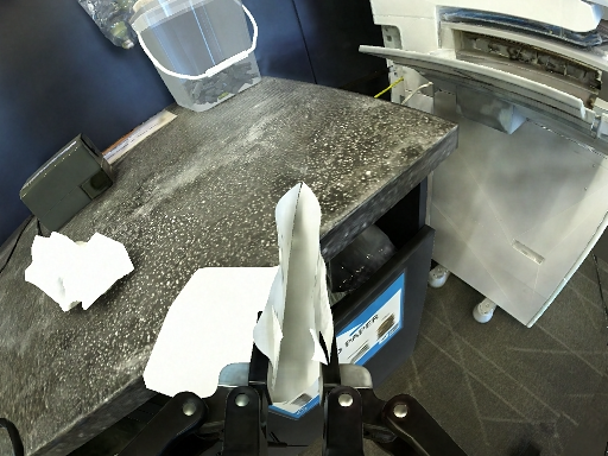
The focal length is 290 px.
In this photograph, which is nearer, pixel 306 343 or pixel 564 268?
pixel 306 343

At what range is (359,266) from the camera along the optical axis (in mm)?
436

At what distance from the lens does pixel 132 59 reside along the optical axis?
1.726ft

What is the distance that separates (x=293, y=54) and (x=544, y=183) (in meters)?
0.76

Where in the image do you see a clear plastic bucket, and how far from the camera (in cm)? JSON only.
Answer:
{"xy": [206, 39], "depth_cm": 41.9}

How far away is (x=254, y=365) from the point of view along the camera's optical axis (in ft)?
0.33

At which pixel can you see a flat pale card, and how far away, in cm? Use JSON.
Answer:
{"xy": [150, 126], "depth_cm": 56.4}

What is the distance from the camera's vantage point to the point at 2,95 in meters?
0.35

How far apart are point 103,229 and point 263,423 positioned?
14.13 inches

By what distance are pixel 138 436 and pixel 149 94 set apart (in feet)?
2.40

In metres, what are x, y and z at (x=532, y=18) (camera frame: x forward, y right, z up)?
(0.308, 0.400, 0.367)

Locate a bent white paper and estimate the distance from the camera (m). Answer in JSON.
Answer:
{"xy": [295, 353], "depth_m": 0.145}

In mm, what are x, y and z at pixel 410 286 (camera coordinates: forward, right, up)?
(470, 180, -100)

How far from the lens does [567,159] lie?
0.42 m

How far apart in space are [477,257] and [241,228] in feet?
2.83

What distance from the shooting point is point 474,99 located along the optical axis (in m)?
0.44

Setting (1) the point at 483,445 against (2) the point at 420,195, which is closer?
(2) the point at 420,195

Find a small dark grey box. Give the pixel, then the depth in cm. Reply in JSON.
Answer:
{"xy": [55, 182], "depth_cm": 35.1}

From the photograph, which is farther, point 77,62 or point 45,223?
point 77,62

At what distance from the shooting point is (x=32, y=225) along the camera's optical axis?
1.522ft

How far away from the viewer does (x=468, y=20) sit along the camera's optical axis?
423 mm
